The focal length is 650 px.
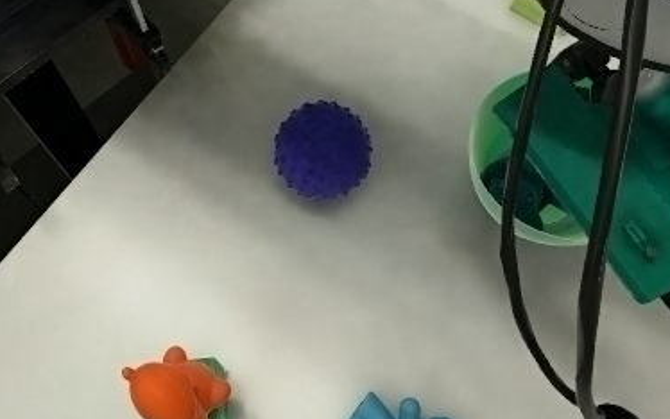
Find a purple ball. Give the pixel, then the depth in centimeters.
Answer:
(332, 136), 52.9 centimeters

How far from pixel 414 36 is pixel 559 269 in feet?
0.864

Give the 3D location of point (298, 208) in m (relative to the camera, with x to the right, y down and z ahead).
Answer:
(-0.036, -0.001, 0.594)

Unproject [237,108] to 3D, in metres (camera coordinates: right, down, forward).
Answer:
(-0.098, -0.100, 0.631)

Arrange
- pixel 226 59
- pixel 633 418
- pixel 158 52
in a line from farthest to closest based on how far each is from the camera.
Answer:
pixel 226 59, pixel 158 52, pixel 633 418

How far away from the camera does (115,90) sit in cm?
125.3

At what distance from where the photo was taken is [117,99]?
1.246m

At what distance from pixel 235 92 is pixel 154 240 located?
0.556 ft

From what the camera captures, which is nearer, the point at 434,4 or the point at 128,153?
the point at 128,153

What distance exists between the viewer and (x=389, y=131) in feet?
2.056

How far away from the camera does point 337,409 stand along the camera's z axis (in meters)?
0.531

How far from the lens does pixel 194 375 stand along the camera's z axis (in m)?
0.453

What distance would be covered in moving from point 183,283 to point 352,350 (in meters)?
0.155

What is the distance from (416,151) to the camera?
62.0 centimetres

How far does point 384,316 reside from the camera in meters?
0.561

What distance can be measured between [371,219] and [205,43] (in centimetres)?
25.2

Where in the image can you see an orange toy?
(178, 398)

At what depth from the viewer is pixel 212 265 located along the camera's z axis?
57.1 cm

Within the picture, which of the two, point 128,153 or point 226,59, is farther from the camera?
point 226,59
